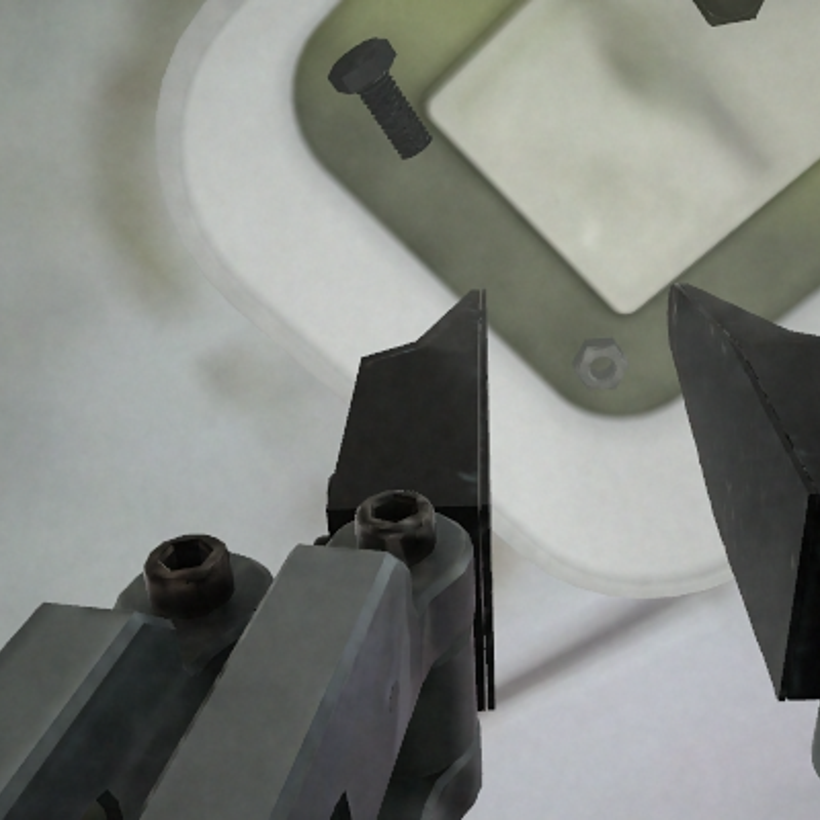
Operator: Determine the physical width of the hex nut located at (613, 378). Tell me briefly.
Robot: Just about 1.2 cm.
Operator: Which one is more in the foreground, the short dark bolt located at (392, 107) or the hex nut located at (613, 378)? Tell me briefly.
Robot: the short dark bolt
